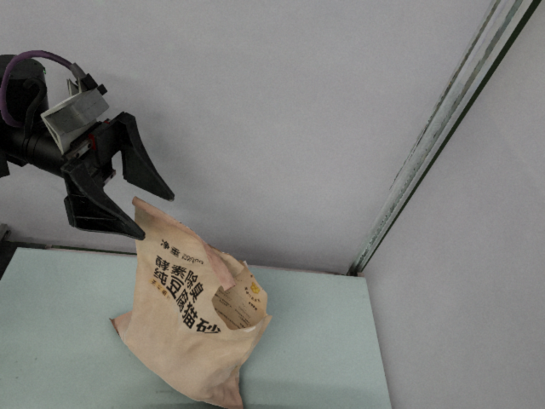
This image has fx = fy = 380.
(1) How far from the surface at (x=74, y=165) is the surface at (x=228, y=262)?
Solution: about 8.6 inches
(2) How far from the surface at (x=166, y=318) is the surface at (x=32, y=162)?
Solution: about 10.9 inches
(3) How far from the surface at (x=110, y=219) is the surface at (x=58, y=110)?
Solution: about 5.3 inches
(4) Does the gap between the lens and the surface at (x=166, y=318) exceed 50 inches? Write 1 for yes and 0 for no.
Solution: 0
